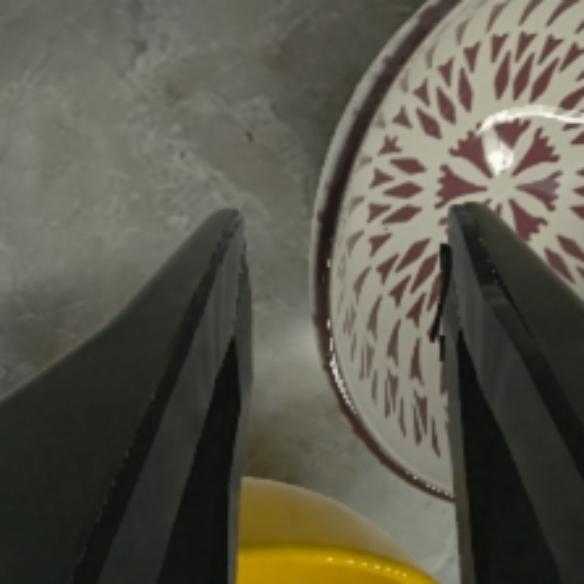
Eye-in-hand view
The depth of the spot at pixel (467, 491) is 7.3 centimeters.
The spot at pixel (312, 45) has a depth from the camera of 14.6 centimeters.
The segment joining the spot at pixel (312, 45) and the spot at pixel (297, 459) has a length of 10.8 centimeters.
